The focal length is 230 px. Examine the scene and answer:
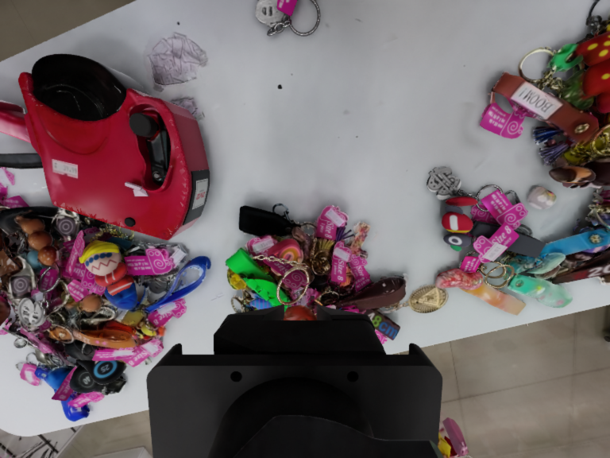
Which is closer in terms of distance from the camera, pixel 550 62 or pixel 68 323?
pixel 550 62

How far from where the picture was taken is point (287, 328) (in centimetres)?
10.0

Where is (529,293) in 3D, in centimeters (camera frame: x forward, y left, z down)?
(25.9, -25.7, 7.3)

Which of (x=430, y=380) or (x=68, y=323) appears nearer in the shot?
(x=430, y=380)

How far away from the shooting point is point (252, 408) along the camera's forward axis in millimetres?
69

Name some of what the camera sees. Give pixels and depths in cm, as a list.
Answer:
- blue loop key fob (202,261): 27.2 cm
- red price labeller (138,185): 20.2 cm

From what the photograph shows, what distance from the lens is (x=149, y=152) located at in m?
0.200

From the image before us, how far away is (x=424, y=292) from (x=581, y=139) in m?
0.210

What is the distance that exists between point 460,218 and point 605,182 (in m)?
0.120

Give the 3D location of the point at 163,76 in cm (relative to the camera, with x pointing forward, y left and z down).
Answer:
(21.8, 13.7, -14.7)

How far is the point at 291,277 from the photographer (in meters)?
0.198

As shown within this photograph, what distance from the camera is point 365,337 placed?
0.298 feet

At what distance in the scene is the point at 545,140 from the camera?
0.221m

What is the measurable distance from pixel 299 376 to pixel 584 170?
300 mm

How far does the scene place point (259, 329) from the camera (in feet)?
0.326

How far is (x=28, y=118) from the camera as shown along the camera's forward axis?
0.193m

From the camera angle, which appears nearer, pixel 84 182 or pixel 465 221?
pixel 84 182

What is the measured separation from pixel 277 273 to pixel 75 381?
0.345 m
